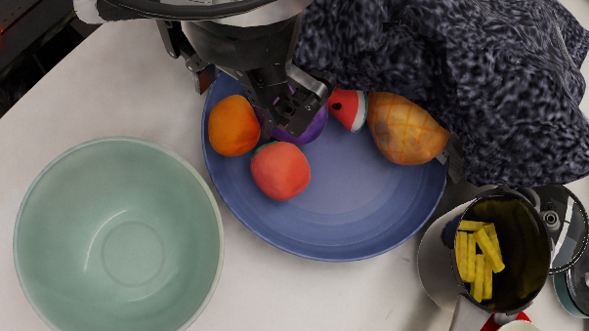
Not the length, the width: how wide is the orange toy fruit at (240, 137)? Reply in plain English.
Just about 4.7 cm.
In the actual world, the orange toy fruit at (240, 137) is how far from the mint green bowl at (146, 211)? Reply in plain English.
Close to 11.1 cm.
